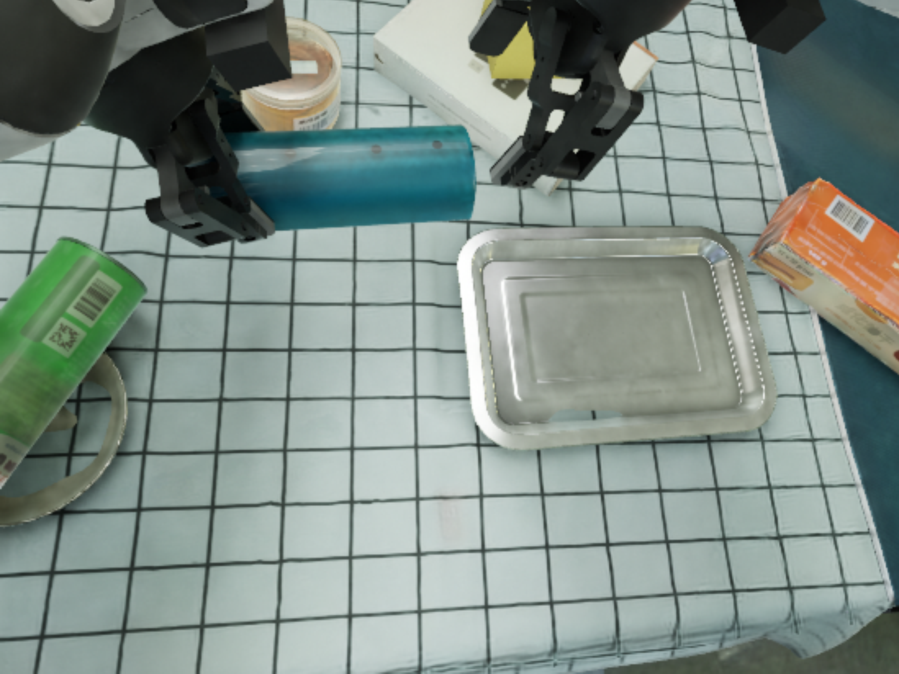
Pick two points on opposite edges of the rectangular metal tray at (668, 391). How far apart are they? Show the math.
Actual size ≈ 18.4 cm
Opposite edges: (608, 225), (626, 441)
Size in the image = √((626 − 608)² + (441 − 225)²) = 217 px
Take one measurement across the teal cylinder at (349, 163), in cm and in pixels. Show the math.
Actual size ≈ 5.9 cm
Opposite edges: (348, 129), (352, 227)
Size in the image = √((352 − 348)² + (227 − 129)²) = 98 px
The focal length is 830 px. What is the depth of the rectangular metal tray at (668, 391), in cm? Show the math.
Depth = focal length × actual size ÷ size in the image = 830 × 18.4 ÷ 217 = 70.4 cm
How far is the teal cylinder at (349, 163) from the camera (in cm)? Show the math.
Depth = focal length × actual size ÷ size in the image = 830 × 5.9 ÷ 98 = 50.0 cm
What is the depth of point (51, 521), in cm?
53.8
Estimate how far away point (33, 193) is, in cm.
62.6
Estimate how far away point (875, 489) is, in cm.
68.5
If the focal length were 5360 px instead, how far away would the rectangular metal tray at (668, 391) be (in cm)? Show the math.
Depth = focal length × actual size ÷ size in the image = 5360 × 18.4 ÷ 217 = 454.5 cm
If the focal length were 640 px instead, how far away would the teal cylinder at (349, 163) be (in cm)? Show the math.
Depth = focal length × actual size ÷ size in the image = 640 × 5.9 ÷ 98 = 38.5 cm
